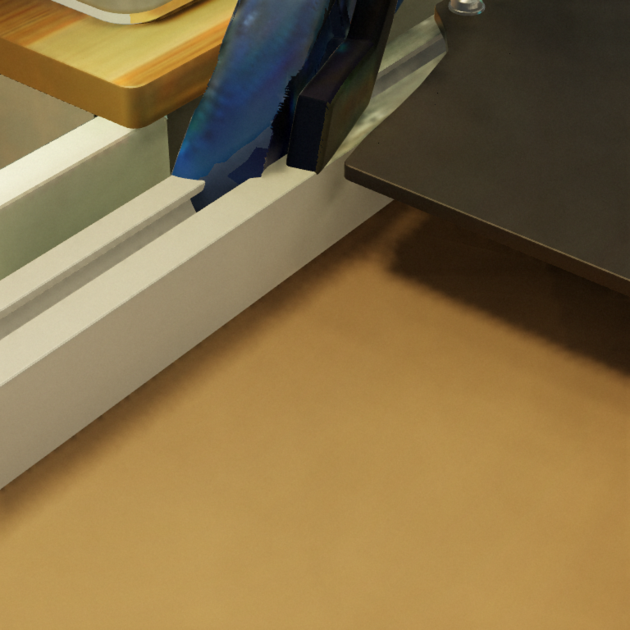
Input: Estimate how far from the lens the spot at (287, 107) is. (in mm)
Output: 274 millimetres.
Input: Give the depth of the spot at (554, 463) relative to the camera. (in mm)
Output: 237 millimetres.
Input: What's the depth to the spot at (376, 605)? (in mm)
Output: 212 millimetres.
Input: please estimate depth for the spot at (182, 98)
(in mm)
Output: 361 millimetres.
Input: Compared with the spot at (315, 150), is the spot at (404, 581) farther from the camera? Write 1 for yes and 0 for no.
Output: 0
